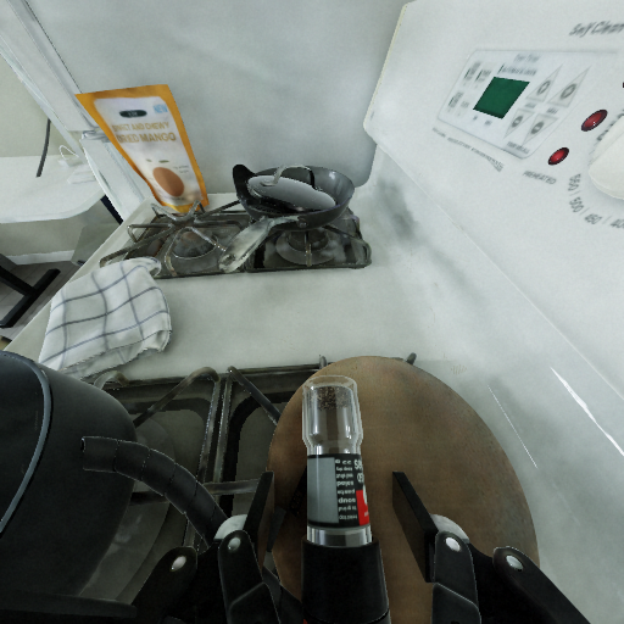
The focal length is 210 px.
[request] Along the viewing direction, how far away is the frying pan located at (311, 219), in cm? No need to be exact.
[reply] Approx. 32 centimeters
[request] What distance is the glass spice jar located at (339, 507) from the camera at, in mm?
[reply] Approx. 109 millimeters
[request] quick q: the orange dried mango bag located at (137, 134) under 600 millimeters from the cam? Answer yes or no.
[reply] Yes
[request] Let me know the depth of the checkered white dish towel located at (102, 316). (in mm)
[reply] Approx. 271 millimeters
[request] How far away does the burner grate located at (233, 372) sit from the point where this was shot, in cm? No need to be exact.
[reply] Approx. 21 centimeters
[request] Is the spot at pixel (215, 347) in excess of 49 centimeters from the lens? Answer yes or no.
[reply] No
